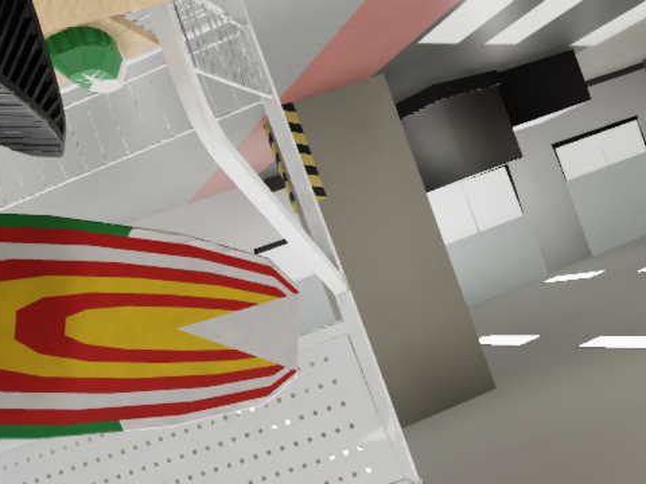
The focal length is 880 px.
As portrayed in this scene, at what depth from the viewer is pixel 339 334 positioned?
89.5cm

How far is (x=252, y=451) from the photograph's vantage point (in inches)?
36.42

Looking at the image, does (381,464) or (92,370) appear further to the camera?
(381,464)

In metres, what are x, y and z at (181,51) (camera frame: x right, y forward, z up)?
(-0.104, 0.650, 0.140)

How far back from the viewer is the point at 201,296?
21.3 centimetres

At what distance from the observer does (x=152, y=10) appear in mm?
652

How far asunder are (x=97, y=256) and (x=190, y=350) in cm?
3.1

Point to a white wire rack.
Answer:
(380, 440)

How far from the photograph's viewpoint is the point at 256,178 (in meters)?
0.718

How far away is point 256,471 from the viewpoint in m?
0.926

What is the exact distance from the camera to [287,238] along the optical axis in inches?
31.04

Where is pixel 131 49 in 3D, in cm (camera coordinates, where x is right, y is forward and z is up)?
(-18.3, 84.5, 18.4)

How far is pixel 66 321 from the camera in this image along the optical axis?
0.668ft

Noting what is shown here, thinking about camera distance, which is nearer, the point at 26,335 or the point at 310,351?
the point at 26,335

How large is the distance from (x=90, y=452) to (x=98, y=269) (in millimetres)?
817

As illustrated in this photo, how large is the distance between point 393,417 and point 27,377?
2.362ft

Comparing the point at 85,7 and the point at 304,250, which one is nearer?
the point at 85,7

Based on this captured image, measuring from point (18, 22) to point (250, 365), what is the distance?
9.6 cm
